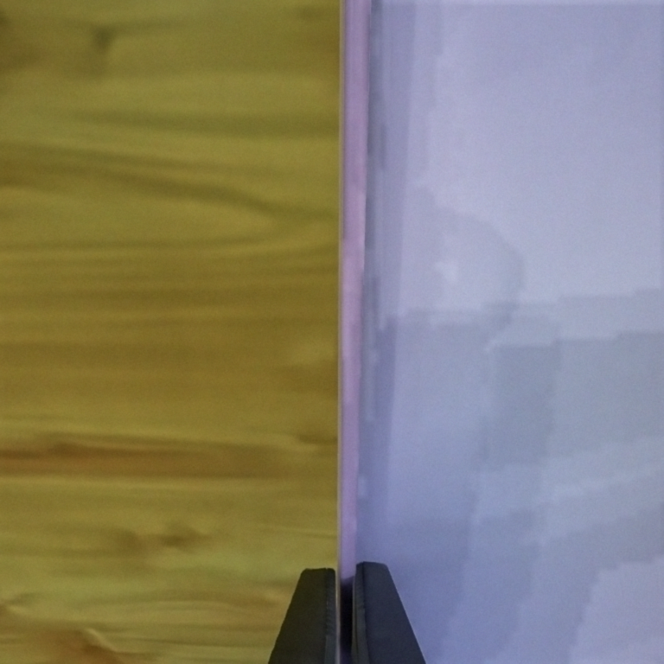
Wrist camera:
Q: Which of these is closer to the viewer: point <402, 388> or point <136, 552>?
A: point <402, 388>
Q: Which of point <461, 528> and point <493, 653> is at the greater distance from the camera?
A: point <493, 653>
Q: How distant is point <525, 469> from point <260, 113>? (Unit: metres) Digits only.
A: 0.152
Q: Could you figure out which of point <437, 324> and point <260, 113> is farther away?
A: point <260, 113>
